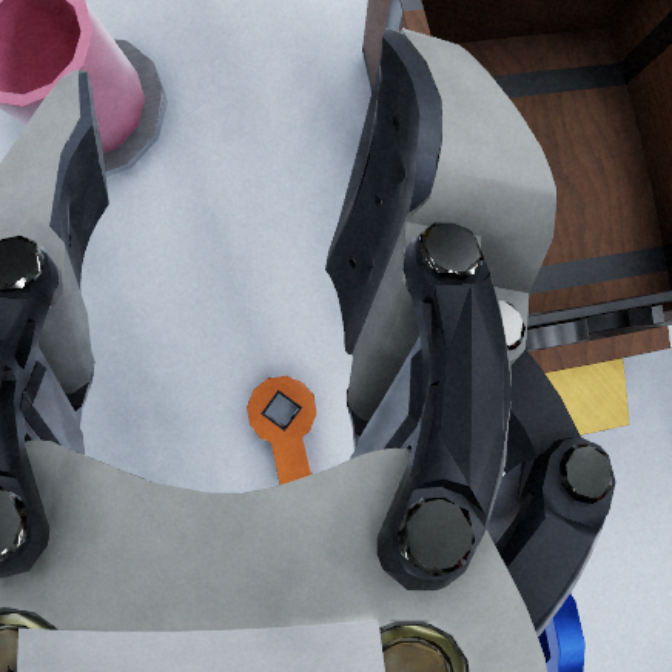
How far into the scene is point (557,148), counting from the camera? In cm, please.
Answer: 27.0
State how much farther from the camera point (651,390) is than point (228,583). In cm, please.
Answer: 21.3
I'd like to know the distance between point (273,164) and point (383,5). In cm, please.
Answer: 9.1
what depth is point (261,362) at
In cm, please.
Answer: 27.6
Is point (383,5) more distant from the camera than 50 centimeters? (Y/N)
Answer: N
